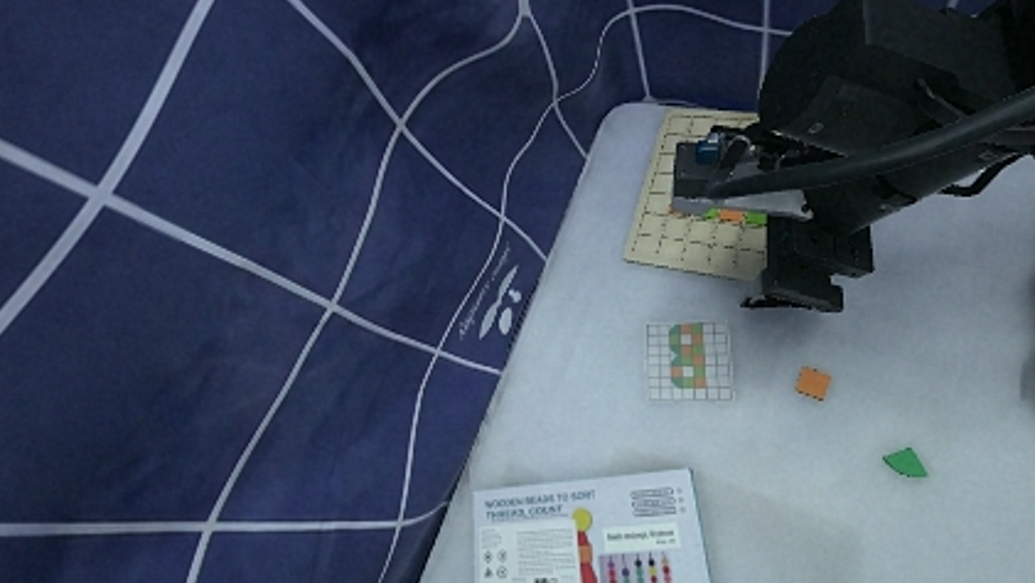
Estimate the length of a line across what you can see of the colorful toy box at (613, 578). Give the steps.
Real span ≈ 22.2 cm
Opposite edges: (475, 581), (712, 576)
Span in pixels = sqrt((712 - 475)^2 + (581 - 576)^2) = 237 px
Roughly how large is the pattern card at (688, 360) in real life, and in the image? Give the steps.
Real span ≈ 8.9 cm
Opposite edges: (644, 360), (730, 360)
Span in pixels = 730 - 644 = 86 px
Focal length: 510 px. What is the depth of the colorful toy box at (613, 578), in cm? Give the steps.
Depth = focal length * real span / span in pixels = 510 * 22.2 / 237 = 47.8 cm
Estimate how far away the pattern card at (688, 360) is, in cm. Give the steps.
Depth = focal length * real span / span in pixels = 510 * 8.9 / 86 = 52.8 cm
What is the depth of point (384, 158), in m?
0.39
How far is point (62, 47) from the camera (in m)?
0.20
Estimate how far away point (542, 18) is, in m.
0.45
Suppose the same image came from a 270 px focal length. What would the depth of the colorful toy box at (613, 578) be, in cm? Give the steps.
Depth = focal length * real span / span in pixels = 270 * 22.2 / 237 = 25.3 cm
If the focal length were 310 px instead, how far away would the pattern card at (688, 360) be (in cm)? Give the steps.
Depth = focal length * real span / span in pixels = 310 * 8.9 / 86 = 32.1 cm
